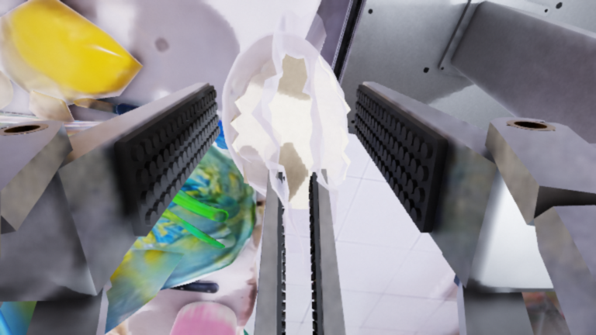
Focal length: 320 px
Question: Sideways, where's the green spatula at (x=203, y=210) compared to the fingertips?
Options: left by 11.9 centimeters | right by 11.9 centimeters
Answer: left by 11.9 centimeters

Question: Would moving the gripper 60 centimeters in its pointing direction leave it still before the green spatula at (x=203, y=210)?
Options: No | Yes
Answer: No

Question: What left-right shift would put the TCP in line with the green spoon at (x=200, y=233)?
Options: left by 12.9 centimeters | right by 12.9 centimeters
Answer: left by 12.9 centimeters

Question: how far is the spot at (x=15, y=53) away from the gripper tips
Options: 34.1 centimeters | 17.3 centimeters
Answer: 34.1 centimeters

Question: Describe the move, relative to the hand, that would put the fingertips at the spot at (x=100, y=46).
Options: left by 18.1 centimeters, up by 1.8 centimeters and forward by 20.3 centimeters | right by 18.1 centimeters, up by 1.8 centimeters and forward by 20.3 centimeters
Answer: left by 18.1 centimeters, up by 1.8 centimeters and forward by 20.3 centimeters

Question: What forward distance along the gripper's axis separates the fingertips from the green spoon at (x=200, y=233)?
Options: 12.3 centimeters | 55.1 centimeters | 5.8 centimeters | 26.0 centimeters
Answer: 26.0 centimeters

